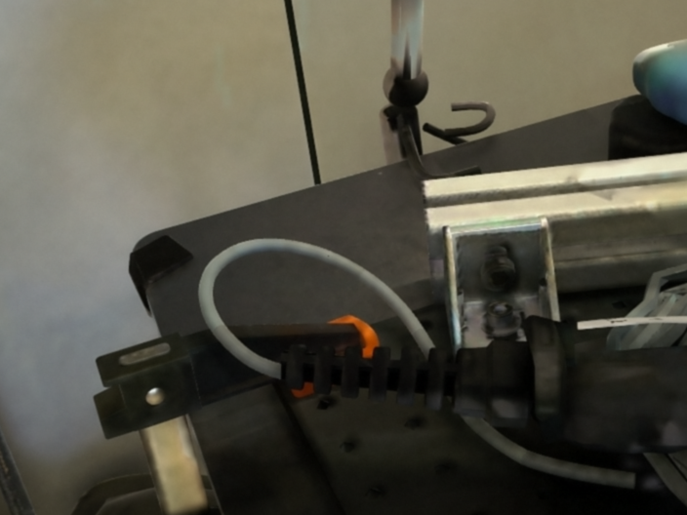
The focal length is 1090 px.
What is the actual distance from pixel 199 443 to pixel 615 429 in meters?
0.16

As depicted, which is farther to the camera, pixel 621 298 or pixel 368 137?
pixel 368 137

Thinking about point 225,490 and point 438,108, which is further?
point 438,108

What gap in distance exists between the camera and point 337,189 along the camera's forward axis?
56.9cm

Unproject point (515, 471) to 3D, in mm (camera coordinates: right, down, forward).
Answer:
(59, 73, 373)

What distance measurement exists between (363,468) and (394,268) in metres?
0.14

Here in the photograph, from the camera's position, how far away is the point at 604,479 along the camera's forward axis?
359mm

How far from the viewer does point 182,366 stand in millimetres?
395

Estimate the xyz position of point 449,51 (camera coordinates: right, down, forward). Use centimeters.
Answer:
(12.2, -23.8, 126.1)

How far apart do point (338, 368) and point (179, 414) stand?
0.07 m

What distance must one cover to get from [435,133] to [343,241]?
5.08 inches

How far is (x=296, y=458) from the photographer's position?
40.6 centimetres

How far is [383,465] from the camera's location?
1.256ft

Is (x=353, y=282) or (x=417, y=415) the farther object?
(x=353, y=282)

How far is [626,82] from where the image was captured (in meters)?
1.38

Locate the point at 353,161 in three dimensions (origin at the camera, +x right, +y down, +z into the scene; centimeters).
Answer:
(1.2, -11.4, 128.7)

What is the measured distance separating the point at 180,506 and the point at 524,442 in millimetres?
143

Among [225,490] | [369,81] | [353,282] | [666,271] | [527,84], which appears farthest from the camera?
[527,84]

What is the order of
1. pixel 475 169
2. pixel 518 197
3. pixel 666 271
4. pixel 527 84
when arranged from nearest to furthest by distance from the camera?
pixel 666 271 < pixel 518 197 < pixel 475 169 < pixel 527 84

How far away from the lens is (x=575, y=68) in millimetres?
1339

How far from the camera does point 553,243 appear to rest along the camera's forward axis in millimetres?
435

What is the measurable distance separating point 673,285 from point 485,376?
130mm

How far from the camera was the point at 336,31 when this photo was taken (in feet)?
3.92
